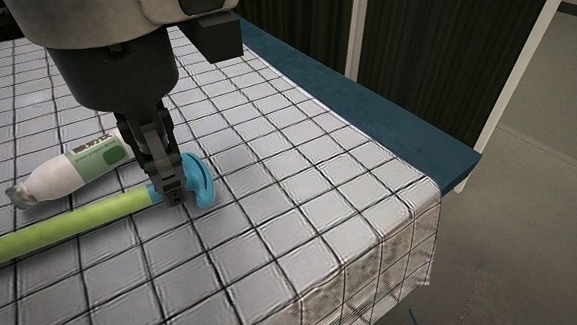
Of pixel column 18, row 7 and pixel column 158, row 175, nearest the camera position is pixel column 18, row 7.
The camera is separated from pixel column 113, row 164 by 34.5 cm.
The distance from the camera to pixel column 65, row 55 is 18.5 cm.
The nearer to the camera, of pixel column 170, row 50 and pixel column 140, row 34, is pixel column 140, row 34.
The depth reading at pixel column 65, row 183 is 31.2 cm.
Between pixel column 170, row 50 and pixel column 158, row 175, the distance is 9.0 cm.
